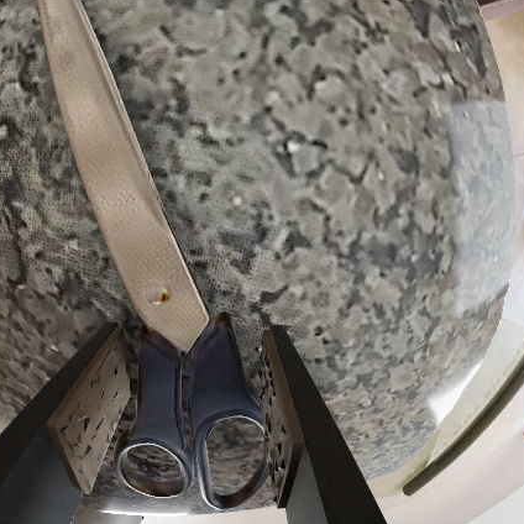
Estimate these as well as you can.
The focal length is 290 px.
- What's the along-axis gap between the gripper tips and the surface at (418, 320)?
- approximately 1.9 cm
- do i go right to grab the surface at (371, 202)? Return a boolean.
- true
- Tell me how to nudge the arm so it's aiming right at the surface at (241, 253).
- right: 1.5 cm, up: 3.2 cm
- What is the up/down distance the TCP must travel in the tool frame to align with the surface at (371, 202)?
- up: 5.0 cm
